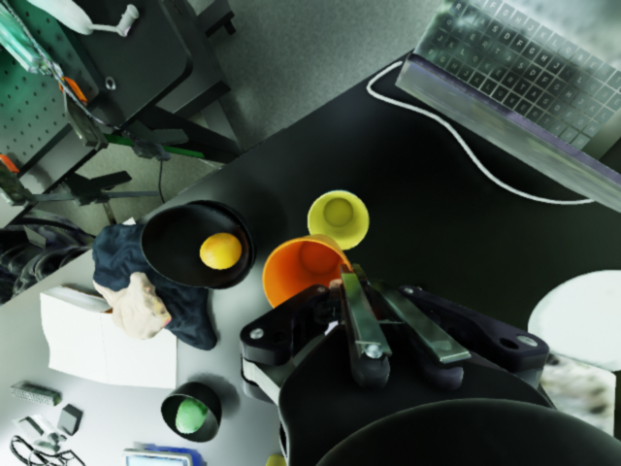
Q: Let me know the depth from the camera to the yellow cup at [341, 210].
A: 12.1 in
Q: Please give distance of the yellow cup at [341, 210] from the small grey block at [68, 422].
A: 45.9 in
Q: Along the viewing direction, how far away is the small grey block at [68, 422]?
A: 25.1 in
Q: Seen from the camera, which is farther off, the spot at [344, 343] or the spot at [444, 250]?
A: The spot at [444, 250]
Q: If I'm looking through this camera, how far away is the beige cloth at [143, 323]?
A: 13.9 in
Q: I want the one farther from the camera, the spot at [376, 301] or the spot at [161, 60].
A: The spot at [161, 60]
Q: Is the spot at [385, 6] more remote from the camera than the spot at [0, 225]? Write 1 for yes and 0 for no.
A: 1
